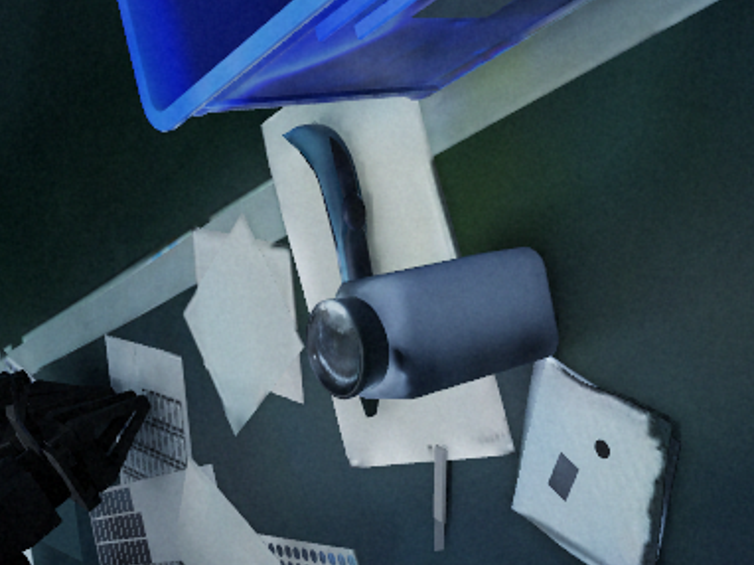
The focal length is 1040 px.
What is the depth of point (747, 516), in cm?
47.7
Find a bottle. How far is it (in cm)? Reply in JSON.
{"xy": [452, 317], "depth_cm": 51.5}
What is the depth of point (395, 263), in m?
0.66
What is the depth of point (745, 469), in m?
0.47
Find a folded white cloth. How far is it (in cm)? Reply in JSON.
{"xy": [612, 494], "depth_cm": 53.3}
